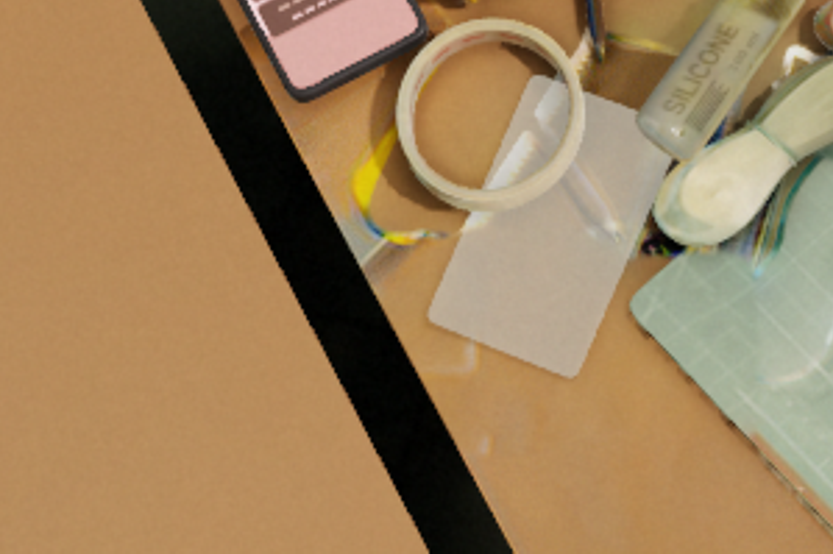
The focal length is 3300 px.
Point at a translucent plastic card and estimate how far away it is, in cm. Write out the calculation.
Location: (550, 254)
Edge pixels: (499, 350), (608, 100)
Size in pixels = sqrt((608 - 499)^2 + (350 - 100)^2) = 273 px
Real size ≈ 12.4 cm
Depth = focal length * real size / size in pixels = 3300 * 12.4 / 273 = 149.9 cm
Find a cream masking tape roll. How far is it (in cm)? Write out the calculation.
Location: (575, 132)
Edge pixels: (396, 115), (585, 115)
Size in pixels = 585 - 396 = 189 px
Real size ≈ 8.3 cm
Depth = focal length * real size / size in pixels = 3300 * 8.3 / 189 = 144.9 cm
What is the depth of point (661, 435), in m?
1.41
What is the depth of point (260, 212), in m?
2.23
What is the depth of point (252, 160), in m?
2.24
